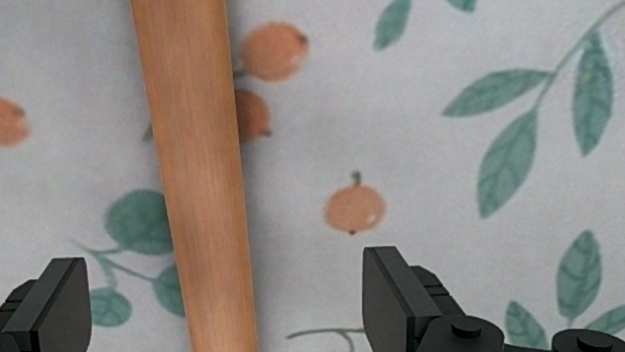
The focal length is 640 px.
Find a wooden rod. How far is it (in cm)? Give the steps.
Location: (202, 172)
Opposite edges: (146, 95), (232, 80)
Apparent span = √((232 − 146)² + (95 − 80)²) = 87 px
Real span ≈ 2.7 cm
Distance = focal length × real span ÷ apparent span = 640 × 2.7 ÷ 87 = 19.9 cm
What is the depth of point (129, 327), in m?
0.271
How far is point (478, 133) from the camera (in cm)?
22.9
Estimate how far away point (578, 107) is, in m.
0.225
